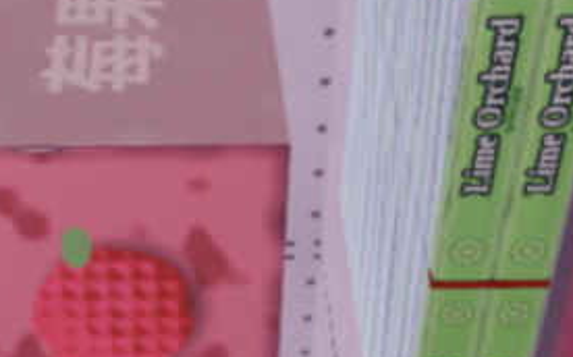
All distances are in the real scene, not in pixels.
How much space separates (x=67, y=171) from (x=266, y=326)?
1.10 inches

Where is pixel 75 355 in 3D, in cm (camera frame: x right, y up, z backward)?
(-2.2, -1.9, -14.1)

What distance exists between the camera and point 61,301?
0.137 metres

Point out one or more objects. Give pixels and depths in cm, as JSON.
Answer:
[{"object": "red candy box", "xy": [108, 162], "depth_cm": 12.8}, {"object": "green gum box", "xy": [468, 50], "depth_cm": 20.2}]

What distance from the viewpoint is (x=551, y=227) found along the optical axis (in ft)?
0.739

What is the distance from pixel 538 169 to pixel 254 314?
0.293 feet

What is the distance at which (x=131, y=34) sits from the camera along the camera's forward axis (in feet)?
0.477

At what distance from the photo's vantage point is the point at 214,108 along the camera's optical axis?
5.23 inches

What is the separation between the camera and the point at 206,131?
129 millimetres

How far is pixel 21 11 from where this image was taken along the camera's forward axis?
0.149 m

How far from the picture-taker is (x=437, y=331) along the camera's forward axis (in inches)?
9.46

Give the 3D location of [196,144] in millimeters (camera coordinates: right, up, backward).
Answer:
(-9, 3, -127)

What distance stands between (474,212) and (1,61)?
10.4 centimetres

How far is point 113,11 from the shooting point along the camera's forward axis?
0.150 metres
